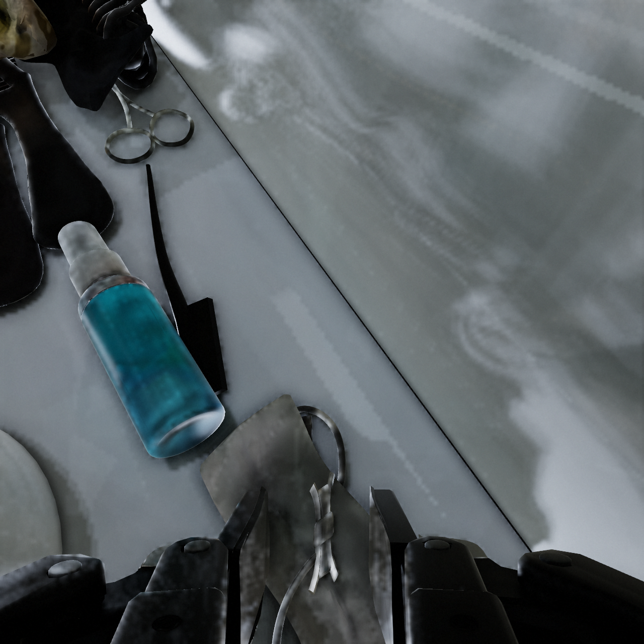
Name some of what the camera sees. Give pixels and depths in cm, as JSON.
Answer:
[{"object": "scissors", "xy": [141, 158], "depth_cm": 23.2}, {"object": "small teal spray bottle", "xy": [152, 395], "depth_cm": 14.4}, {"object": "black tail comb", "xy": [201, 326], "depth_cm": 18.4}]

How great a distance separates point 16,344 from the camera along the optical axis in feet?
0.597

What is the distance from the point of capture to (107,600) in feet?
0.252

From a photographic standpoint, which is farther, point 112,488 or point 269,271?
point 269,271

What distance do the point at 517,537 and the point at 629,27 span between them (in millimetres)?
143

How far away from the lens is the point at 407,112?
0.352 feet

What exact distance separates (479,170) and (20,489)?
148 millimetres

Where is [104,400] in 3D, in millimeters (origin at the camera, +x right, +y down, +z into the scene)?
(-80, 29, 171)

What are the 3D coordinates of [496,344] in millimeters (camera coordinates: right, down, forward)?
(44, 6, 117)

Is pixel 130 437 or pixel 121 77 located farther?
pixel 121 77

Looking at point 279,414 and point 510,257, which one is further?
point 279,414

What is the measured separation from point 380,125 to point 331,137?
0.029 meters

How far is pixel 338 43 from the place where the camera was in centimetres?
11.9

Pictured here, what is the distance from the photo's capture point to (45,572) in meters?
0.075

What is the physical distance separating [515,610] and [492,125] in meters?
0.083

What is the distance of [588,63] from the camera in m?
0.067

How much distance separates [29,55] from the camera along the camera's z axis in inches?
9.31

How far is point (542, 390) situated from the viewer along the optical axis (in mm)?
109
